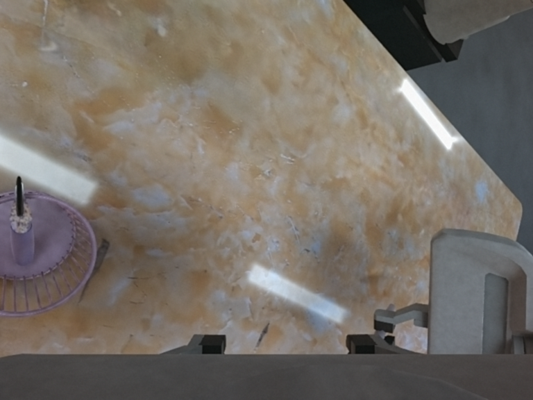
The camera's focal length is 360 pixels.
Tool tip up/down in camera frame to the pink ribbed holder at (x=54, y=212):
up
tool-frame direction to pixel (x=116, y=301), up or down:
down
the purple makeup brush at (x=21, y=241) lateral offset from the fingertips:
left by 7.0 inches
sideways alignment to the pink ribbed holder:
left by 7.8 inches
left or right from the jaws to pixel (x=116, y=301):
left
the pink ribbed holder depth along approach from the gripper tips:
5.8 inches
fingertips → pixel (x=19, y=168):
10.8 inches
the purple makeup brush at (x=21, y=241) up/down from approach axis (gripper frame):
up by 1.8 inches
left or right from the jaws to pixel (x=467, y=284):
right
